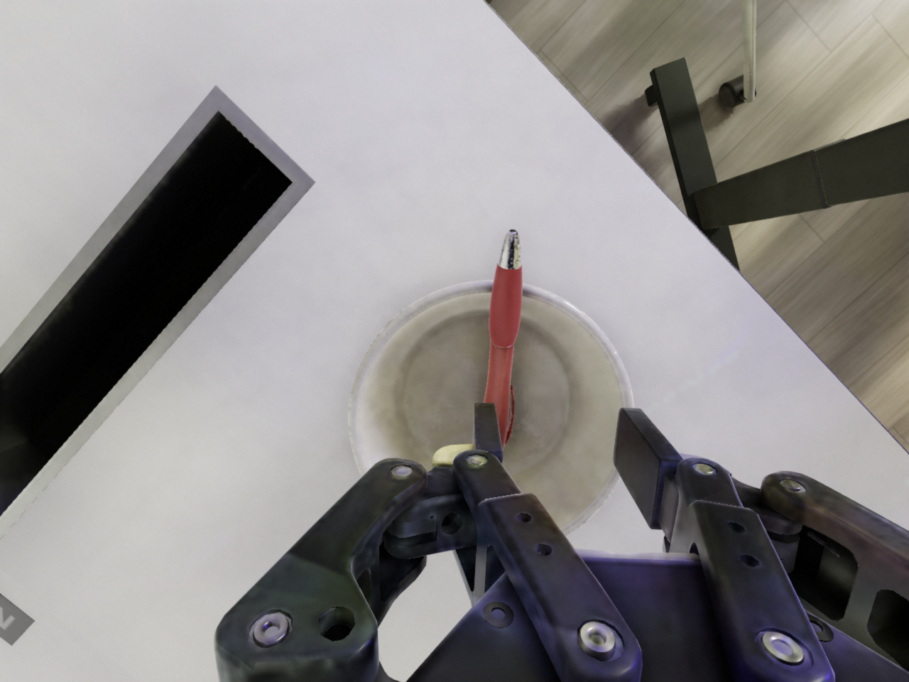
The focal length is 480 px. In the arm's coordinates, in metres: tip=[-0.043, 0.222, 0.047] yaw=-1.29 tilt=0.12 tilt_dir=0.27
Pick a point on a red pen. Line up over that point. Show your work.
Red pen: at (506, 299)
Going straight down, the gripper lands at: (520, 369)
Gap right in the image ≈ -0.016 m
Gap up in the image ≈ 0.043 m
Image right, in the arm's axes = (cos(yaw), sin(yaw)) = (cos(-1.29), sin(-1.29)) = (0.277, -0.961)
Image up, in the arm's axes = (-sin(yaw), cos(yaw)) = (0.961, 0.277)
Move = gap right × image right + gap up × image up = -0.016 × (0.277, -0.961) + 0.043 × (0.961, 0.277) = (0.037, 0.027) m
New position = tip + move = (-0.043, 0.222) + (0.037, 0.027) = (-0.006, 0.249) m
Distance to move = √(0.037² + 0.027²) = 0.046 m
Lined up before moving (within 0.02 m)? 0.046 ≥ 0.02, so no
